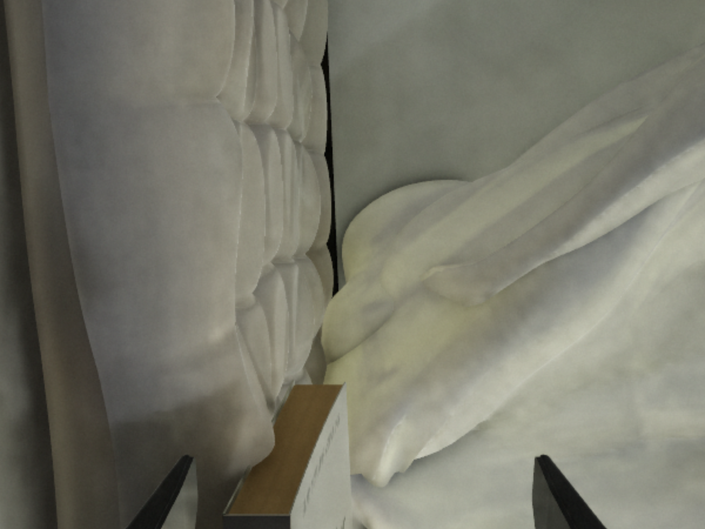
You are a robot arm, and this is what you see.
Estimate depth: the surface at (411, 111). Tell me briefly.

Looking through the camera, the surface at (411, 111) is about 0.638 m away.

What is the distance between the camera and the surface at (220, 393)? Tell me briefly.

The camera sees the surface at (220, 393) at a depth of 0.228 m.

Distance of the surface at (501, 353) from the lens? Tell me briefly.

The range from the camera to the surface at (501, 353) is 0.421 m.

